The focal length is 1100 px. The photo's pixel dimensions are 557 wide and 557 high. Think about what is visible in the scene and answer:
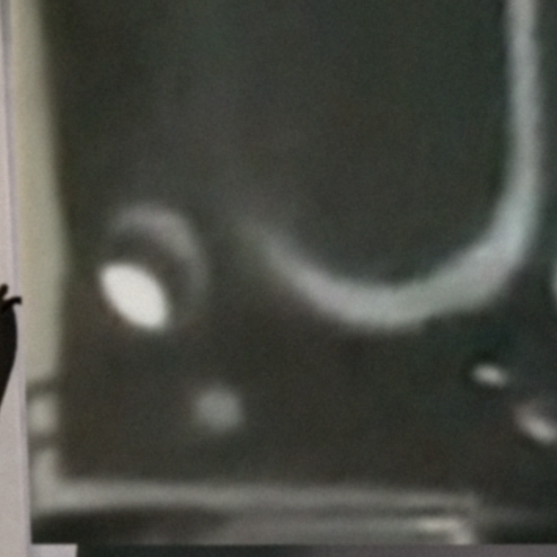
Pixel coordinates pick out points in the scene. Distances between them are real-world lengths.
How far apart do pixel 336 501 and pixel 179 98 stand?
0.043 m

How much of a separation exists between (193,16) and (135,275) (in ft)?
0.084

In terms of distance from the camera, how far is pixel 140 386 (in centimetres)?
11.1

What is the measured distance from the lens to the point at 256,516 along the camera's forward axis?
11.3cm

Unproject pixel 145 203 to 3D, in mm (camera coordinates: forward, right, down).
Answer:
(108, -13, -7)

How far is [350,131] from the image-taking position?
4.14 inches

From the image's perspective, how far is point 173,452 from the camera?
0.113 meters

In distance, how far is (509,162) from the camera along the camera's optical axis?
105 mm

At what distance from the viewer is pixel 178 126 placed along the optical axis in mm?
106

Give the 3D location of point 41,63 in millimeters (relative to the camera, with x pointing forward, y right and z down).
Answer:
(106, -23, -21)

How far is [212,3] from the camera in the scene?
10.4 centimetres

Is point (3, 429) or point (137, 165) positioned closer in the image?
point (137, 165)

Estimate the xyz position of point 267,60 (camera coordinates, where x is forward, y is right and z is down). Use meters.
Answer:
(0.105, -0.001, -0.021)

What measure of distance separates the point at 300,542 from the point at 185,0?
0.055m

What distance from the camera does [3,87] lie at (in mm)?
175

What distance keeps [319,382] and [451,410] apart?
1.3 centimetres

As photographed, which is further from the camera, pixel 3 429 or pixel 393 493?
pixel 3 429

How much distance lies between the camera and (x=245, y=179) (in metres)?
0.107

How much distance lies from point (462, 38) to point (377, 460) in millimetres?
43

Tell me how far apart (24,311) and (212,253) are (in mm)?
20
